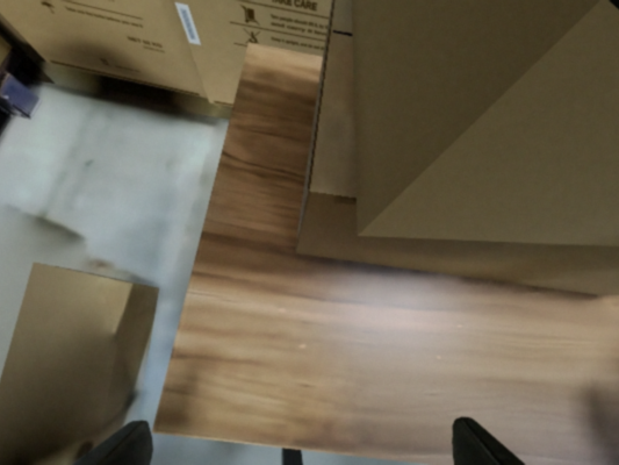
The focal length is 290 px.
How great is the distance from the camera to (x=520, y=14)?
0.059 m

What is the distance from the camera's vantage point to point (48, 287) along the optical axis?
854 millimetres

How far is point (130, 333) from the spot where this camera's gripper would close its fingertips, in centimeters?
101.3

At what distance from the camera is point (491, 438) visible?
76mm

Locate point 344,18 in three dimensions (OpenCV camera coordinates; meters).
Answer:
(0.029, -0.178, 0.236)

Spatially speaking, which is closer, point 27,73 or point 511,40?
point 511,40

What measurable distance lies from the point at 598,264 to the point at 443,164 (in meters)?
0.304

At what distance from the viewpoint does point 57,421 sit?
77.3 centimetres

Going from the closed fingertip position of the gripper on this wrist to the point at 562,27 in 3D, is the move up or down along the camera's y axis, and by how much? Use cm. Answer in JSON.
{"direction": "up", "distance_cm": 9.8}

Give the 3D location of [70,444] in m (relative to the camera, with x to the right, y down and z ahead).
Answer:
(-0.629, 0.556, 0.763)

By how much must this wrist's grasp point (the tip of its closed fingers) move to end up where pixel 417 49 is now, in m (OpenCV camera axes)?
(0.044, -0.132, 0.020)

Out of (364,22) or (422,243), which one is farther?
(422,243)

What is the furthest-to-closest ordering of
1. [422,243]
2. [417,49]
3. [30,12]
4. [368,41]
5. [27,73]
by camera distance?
1. [27,73]
2. [30,12]
3. [422,243]
4. [368,41]
5. [417,49]

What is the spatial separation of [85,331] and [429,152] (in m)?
1.053

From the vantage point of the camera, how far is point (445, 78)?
0.288 feet

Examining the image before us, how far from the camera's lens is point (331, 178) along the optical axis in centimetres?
19.8

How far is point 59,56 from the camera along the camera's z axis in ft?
3.514

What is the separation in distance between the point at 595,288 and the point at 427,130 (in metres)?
0.477

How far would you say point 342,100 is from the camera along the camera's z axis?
215 mm

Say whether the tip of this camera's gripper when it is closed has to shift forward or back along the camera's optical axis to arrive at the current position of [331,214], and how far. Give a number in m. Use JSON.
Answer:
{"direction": "forward", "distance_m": 0.143}

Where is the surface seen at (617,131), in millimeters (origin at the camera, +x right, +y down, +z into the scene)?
(83, -27, 75)

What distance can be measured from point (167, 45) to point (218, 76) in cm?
16.9

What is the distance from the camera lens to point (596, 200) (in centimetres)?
12.2

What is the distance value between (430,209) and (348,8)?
206mm

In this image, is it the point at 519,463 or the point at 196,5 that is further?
the point at 196,5

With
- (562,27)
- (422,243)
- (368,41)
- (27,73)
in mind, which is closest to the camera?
(562,27)

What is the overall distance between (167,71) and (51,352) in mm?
969
